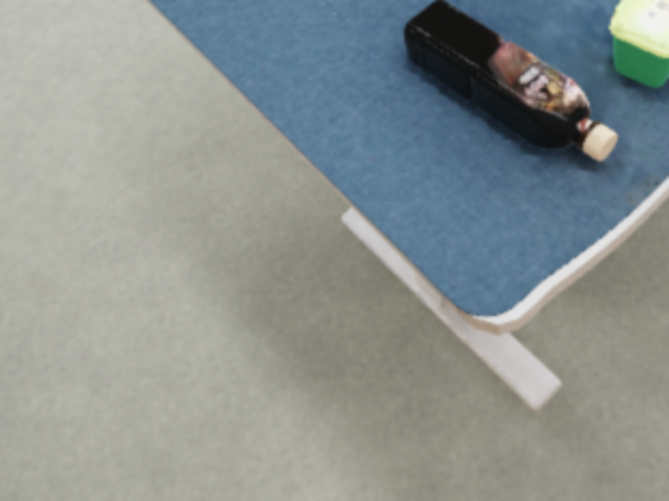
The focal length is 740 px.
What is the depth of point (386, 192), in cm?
74.0
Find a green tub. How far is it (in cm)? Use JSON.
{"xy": [652, 56], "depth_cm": 75.0}
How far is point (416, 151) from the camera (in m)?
0.767
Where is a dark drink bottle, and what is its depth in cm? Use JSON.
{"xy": [530, 89], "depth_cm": 72.7}
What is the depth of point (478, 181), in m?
0.739
